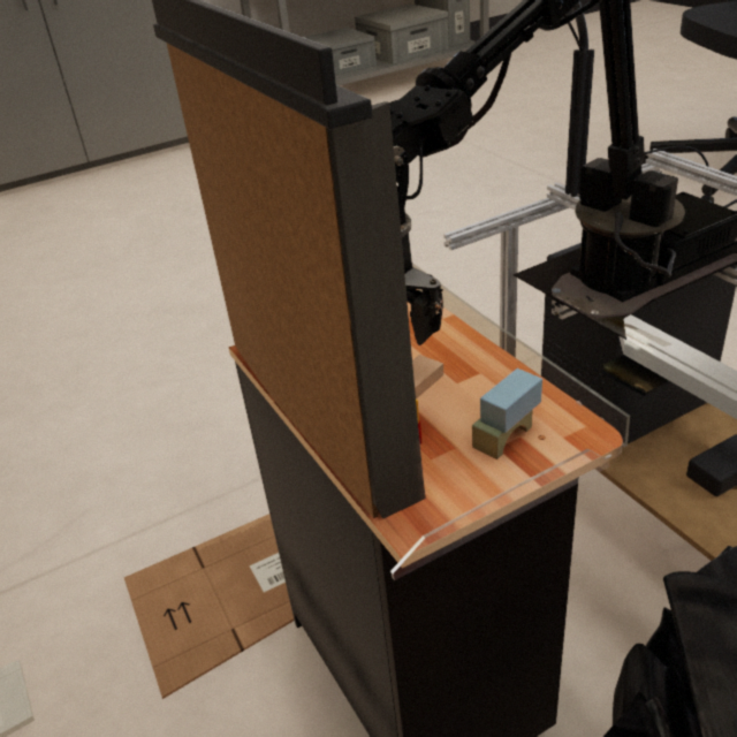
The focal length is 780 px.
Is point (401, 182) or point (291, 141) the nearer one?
point (291, 141)

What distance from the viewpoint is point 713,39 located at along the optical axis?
2142 millimetres

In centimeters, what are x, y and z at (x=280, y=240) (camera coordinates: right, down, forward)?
(-7.2, -10.5, 64.1)

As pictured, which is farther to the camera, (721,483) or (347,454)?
(721,483)

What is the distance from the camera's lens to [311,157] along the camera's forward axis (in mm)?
527

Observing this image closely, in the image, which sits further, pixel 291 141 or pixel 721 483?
pixel 721 483

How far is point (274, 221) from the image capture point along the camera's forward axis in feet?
2.091

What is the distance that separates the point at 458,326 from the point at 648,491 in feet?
1.545

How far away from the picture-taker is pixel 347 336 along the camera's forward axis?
1.933 ft

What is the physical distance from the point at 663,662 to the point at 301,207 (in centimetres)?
43.4

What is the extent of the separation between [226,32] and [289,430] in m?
0.408

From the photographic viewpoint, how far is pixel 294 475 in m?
0.893

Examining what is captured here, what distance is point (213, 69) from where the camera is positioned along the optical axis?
633mm

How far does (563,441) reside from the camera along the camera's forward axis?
2.470ft

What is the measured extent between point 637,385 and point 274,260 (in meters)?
0.421

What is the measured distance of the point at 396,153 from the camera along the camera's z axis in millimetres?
608

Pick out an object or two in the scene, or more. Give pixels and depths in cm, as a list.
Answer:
- green block (492, 448): 73.6 cm
- blue rectangular block (496, 403): 71.6 cm

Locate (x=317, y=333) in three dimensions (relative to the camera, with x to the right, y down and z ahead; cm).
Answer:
(-4.2, -2.9, 64.6)
